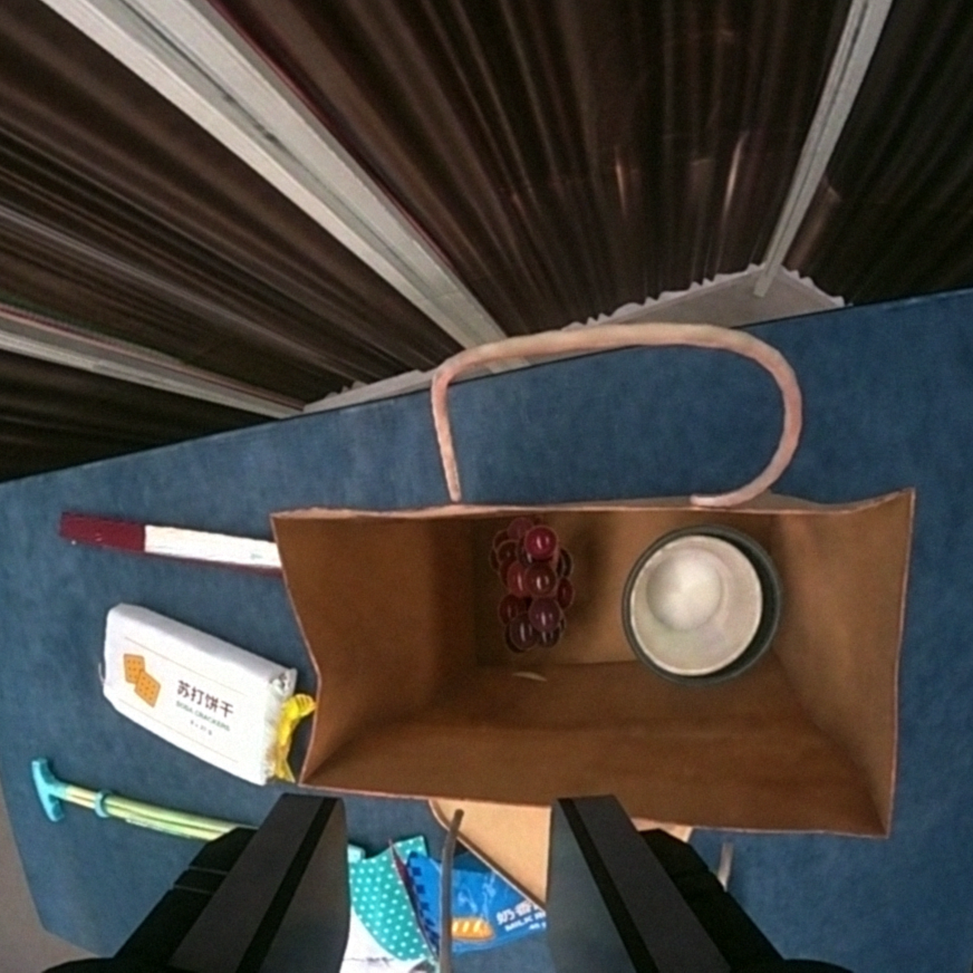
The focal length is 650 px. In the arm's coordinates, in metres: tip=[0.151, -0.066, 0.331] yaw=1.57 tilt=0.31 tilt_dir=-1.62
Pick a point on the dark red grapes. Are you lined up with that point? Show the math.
Dark red grapes: at (530, 572)
Spot straight below the gripper: (621, 579)
Offset right in the image ≈ -0.042 m
Offset up in the image ≈ 0.014 m
Image right, in the arm's axes = (cos(yaw), sin(yaw)) = (cos(1.57), sin(1.57)) = (0.001, 1.000)
Image up, in the arm's axes = (-sin(yaw), cos(yaw)) = (-1.000, 0.001)
Move = offset right * image right + offset up * image up = -0.042 * (0.001, 1.000) + 0.014 * (-1.000, 0.001) = (-0.014, -0.042) m
Goal = tip + move = (0.151, -0.066) + (-0.014, -0.042) = (0.137, -0.108) m
Length of the move = sqrt((-0.014)^2 + (-0.042)^2) = 0.044 m
Lined up (within 0.02 m)? 0.044 >= 0.02, so no
